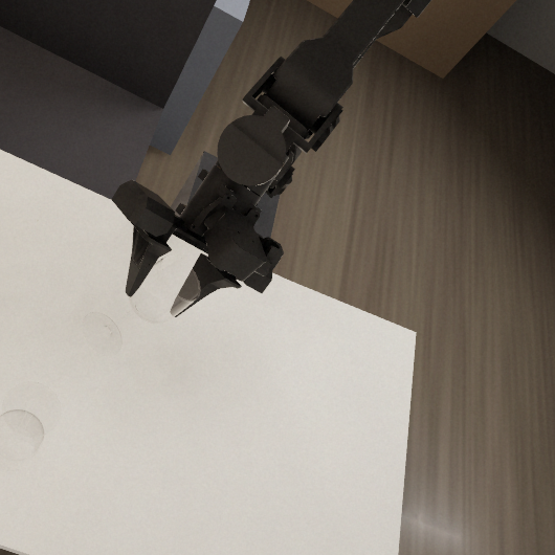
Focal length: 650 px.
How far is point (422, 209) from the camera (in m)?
2.35
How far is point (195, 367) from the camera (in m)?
0.84
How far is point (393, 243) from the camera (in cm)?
221.0
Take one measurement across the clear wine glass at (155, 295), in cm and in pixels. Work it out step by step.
True size ≈ 14.2 cm
Endpoints: (91, 345), (192, 268)
Size in the image = √((192 − 91)² + (345 − 268)²) = 127 px
